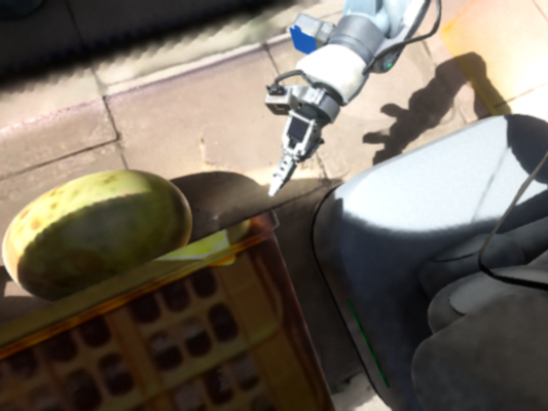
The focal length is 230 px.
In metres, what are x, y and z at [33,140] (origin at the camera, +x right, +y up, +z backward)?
(-0.629, 0.172, -0.653)

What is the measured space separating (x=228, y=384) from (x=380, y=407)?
0.57 m

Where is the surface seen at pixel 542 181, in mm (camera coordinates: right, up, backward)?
(511, 46, -401)

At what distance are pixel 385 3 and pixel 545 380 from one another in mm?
374

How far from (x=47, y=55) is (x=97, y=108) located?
0.687 feet

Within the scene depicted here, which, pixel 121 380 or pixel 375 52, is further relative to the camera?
pixel 375 52

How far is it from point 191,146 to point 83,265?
0.39 m

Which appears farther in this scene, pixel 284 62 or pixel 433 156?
pixel 284 62

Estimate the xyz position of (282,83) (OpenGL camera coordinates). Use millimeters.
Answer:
(30, 372, -703)

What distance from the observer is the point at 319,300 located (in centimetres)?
61.6

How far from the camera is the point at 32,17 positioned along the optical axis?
2.320 ft

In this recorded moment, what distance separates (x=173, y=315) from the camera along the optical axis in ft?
0.82

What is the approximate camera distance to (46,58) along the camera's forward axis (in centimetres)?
69.0

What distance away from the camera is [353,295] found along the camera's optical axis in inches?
15.47

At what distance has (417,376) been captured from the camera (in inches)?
7.17

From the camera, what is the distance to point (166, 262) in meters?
0.24

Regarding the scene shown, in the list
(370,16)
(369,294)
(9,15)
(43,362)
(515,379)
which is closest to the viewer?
(515,379)

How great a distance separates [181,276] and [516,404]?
0.27 meters

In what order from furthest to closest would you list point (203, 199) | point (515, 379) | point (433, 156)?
point (203, 199), point (433, 156), point (515, 379)

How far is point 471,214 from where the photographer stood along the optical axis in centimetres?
38.6

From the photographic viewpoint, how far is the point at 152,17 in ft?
2.37

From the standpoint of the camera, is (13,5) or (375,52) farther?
(13,5)

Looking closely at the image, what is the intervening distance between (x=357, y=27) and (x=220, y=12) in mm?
653
